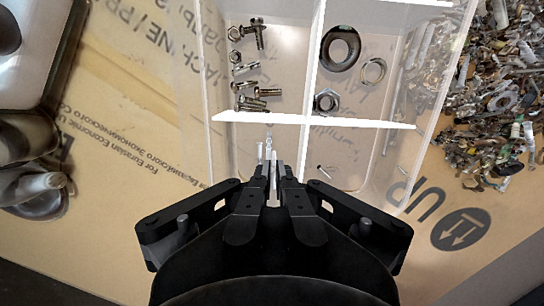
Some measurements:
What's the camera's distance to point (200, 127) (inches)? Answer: 7.4
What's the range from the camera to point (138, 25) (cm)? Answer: 15.4
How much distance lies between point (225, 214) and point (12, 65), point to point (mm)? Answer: 224
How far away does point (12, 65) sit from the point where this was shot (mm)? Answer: 136
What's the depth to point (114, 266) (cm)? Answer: 24.8
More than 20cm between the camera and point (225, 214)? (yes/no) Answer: No.
